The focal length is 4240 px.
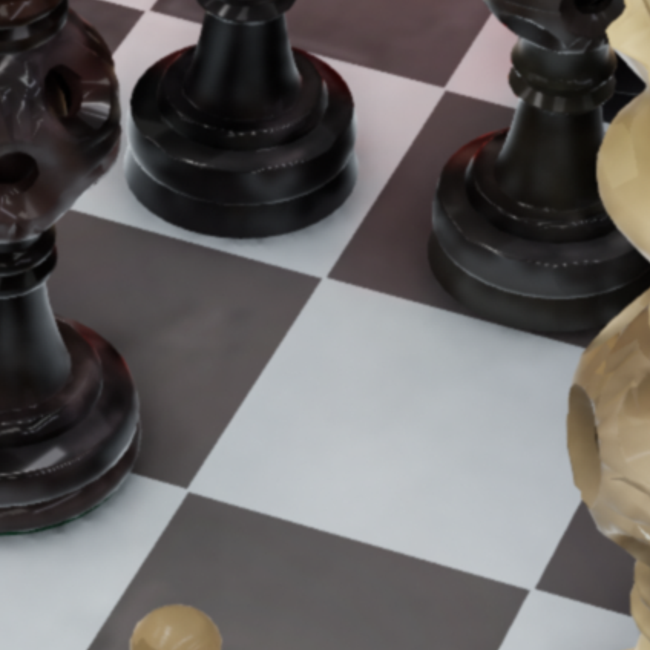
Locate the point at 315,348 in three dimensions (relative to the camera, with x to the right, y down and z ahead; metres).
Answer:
(-0.001, 0.003, 0.480)

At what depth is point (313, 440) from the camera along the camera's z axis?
0.47m

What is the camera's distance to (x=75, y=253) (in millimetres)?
491

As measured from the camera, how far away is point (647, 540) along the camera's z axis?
1.257 ft

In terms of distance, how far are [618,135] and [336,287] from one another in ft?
0.39

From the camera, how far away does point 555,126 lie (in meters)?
0.48

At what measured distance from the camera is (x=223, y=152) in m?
0.49

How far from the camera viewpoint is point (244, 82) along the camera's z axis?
490 millimetres

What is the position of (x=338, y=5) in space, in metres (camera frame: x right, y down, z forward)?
(0.002, -0.040, 0.531)

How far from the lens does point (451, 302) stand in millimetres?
487

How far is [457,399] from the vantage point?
1.555ft
